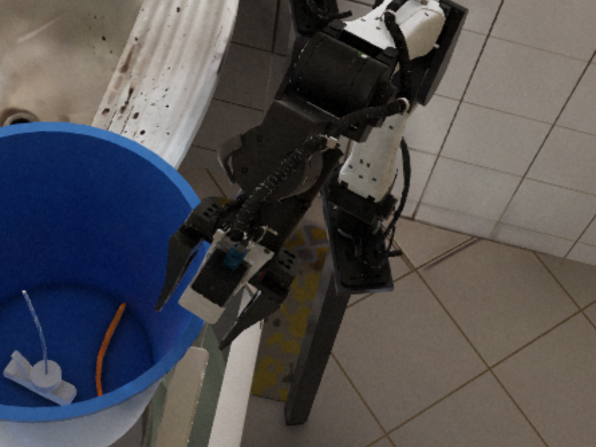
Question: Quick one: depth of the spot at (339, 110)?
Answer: ~29.4 inches.

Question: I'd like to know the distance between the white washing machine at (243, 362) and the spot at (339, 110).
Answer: ~19.2 inches.

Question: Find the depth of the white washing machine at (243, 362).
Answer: ~45.2 inches.

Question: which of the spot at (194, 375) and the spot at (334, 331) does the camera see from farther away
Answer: The spot at (334, 331).

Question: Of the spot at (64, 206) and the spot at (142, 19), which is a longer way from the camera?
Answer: The spot at (142, 19).

